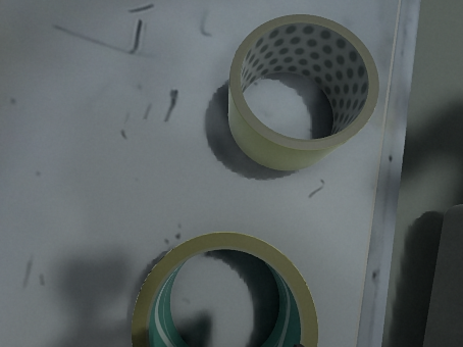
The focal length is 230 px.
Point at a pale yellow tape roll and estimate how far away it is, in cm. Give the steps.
Pixel: (326, 50)
Opposite edges: (303, 14), (303, 168)
Size in the image = 168 − 14 = 154 px
Actual size ≈ 9.5 cm
Depth = focal length × actual size / size in the image = 230 × 9.5 / 154 = 14.2 cm
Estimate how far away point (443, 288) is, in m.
0.51
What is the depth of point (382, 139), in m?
0.18
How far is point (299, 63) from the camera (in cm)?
17.7
